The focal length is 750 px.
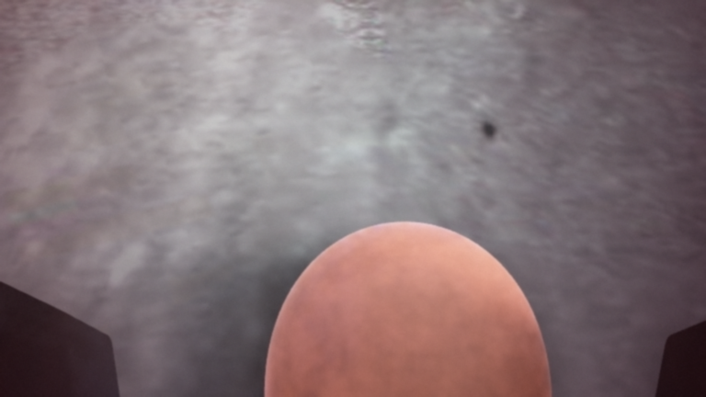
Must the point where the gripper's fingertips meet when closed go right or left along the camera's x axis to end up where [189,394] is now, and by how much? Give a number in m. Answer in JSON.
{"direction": "left", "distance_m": 0.034}

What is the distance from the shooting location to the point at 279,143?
0.170 metres

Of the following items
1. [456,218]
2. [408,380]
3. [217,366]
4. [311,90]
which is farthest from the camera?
[311,90]

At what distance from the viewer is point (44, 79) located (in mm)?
181

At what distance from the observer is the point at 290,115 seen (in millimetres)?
175

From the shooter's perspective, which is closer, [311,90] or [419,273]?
[419,273]

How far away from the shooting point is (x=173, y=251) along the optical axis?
0.152 meters

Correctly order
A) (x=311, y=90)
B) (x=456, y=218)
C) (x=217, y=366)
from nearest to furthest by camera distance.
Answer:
(x=217, y=366)
(x=456, y=218)
(x=311, y=90)

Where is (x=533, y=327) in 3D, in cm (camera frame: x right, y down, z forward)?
(2.6, 1.8, 10.6)

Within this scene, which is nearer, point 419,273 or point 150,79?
point 419,273

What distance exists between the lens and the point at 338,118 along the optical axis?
0.175 meters

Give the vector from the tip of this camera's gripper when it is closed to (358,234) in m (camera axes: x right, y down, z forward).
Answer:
(-0.004, -0.018, 0.011)

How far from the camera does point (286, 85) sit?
181 mm

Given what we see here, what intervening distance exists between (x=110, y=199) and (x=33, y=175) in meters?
0.019

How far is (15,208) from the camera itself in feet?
0.518

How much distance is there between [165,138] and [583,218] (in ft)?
0.309

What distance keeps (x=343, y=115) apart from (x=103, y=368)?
94 millimetres

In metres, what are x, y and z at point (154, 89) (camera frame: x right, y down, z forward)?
(-0.048, -0.026, 0.179)

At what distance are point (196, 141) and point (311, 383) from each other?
3.44 inches

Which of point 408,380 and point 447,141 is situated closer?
point 408,380

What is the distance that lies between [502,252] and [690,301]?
38mm

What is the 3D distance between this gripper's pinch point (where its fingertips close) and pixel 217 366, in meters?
0.047

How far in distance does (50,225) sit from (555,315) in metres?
0.104

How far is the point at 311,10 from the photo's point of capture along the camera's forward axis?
19.8 centimetres

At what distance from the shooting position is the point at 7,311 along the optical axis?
7.1 cm

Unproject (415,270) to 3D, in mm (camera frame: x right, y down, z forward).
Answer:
(9, 10, 102)
